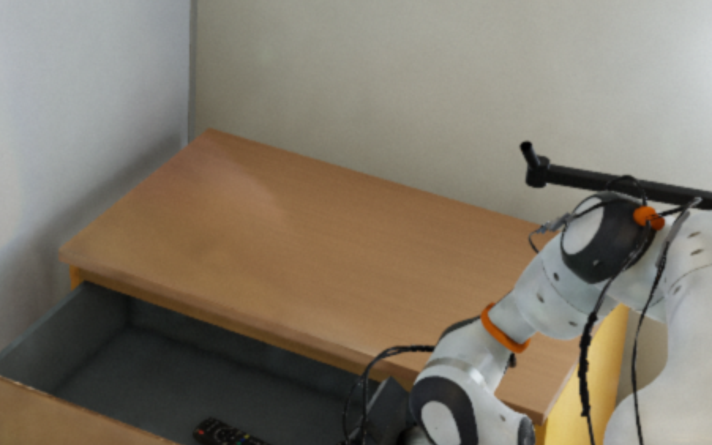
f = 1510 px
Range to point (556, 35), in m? 2.36
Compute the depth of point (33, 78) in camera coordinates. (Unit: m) 2.30
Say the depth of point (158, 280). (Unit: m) 2.29
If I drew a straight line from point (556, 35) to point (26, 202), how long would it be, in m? 0.88
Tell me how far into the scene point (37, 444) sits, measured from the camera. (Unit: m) 2.15
